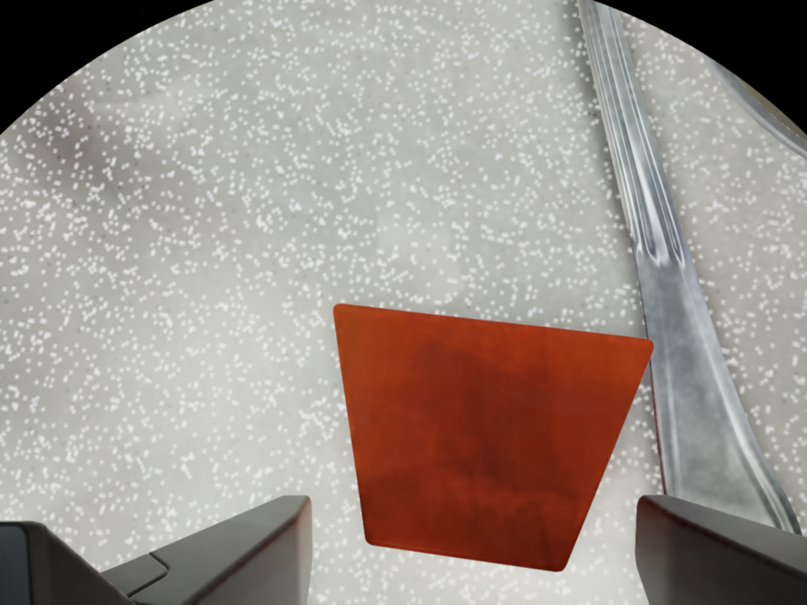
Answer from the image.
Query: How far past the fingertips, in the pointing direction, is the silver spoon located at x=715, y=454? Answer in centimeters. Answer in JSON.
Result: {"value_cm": 2.2}
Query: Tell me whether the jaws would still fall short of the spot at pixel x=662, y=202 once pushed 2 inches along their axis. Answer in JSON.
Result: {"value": false}
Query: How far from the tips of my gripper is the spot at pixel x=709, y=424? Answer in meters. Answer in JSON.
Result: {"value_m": 0.049}
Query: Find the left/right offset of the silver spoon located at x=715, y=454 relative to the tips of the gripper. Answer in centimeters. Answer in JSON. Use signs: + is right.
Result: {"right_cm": 4.3}
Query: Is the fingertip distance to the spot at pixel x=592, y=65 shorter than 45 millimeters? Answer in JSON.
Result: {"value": false}
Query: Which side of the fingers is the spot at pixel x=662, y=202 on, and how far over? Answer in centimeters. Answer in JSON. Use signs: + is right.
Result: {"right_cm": 3.6}
